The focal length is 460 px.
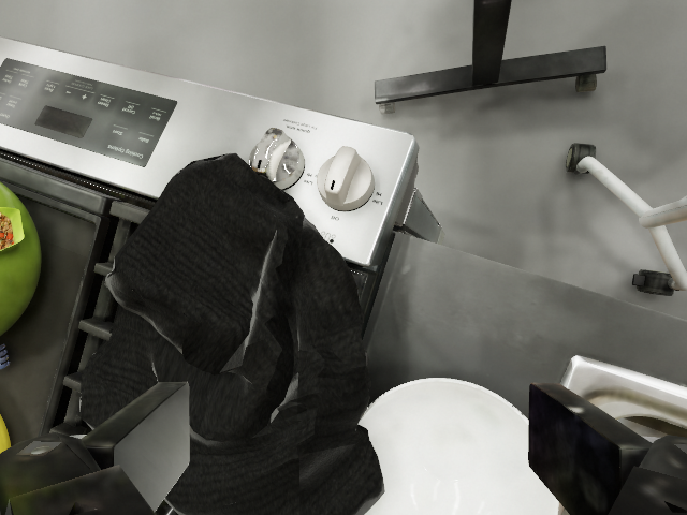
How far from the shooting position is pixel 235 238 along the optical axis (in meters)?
0.396

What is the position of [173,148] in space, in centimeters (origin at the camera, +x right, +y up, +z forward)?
(-17.3, 11.1, 46.4)

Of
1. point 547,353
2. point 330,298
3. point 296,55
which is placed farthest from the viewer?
point 296,55

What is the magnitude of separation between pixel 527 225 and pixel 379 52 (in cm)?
66.4

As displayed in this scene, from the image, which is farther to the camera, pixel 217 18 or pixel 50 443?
pixel 217 18

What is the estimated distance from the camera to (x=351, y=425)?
0.381 m

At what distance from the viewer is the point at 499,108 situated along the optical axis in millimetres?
1261

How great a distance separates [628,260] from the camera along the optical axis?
3.856 feet

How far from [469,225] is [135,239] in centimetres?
102.4

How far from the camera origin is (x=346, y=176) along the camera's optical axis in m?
0.380

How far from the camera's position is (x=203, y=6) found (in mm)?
1510

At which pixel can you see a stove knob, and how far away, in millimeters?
[284,171], 412 millimeters

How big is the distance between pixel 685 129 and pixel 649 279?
394 millimetres

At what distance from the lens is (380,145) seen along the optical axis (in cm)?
42.2

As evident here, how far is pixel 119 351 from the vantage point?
1.420 ft

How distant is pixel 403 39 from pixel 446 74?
8.34 inches

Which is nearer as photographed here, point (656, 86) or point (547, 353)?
point (547, 353)

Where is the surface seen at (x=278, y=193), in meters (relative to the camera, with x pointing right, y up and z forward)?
(-0.057, 0.056, 0.402)
